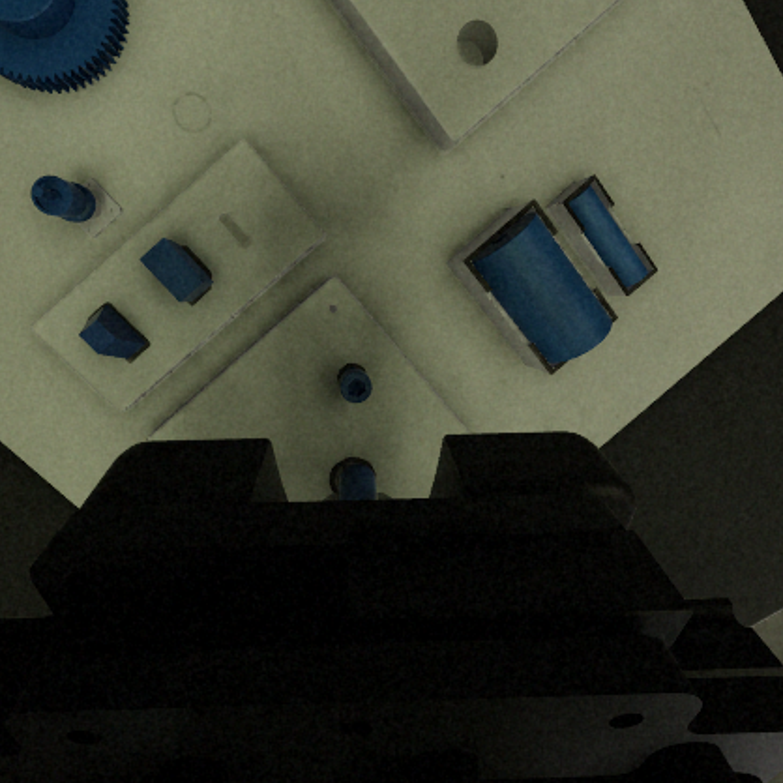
To get my fingers lined up with the small blue block near x=105, y=332, which way and how far do I move sideways in mm? 93 left
To get my fingers lined up with the thin blue cylinder near x=587, y=208, which way and how far do I move sideways in mm? 102 right
To get my fingers lined up with the large blue gear near x=30, y=36, which way and how far do I move sideways in mm? 117 left
